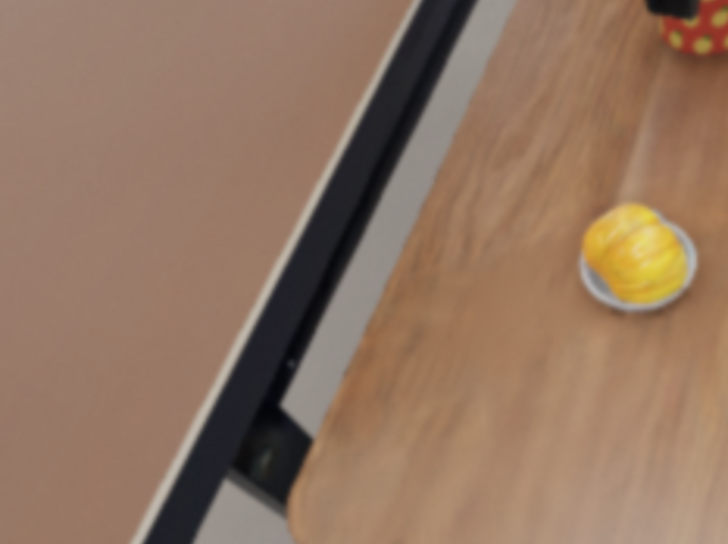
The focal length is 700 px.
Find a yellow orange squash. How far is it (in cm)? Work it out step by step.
Pixel: (629, 267)
Edge pixels: (599, 218), (674, 293)
Size in pixels = √((674 − 599)² + (293 − 218)²) = 106 px
Real size ≈ 5.8 cm
Distance = focal length × real size / size in pixels = 700 × 5.8 / 106 = 38.3 cm
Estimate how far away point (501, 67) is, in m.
0.531
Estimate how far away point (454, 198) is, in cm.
47.7
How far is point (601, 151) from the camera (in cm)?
46.5
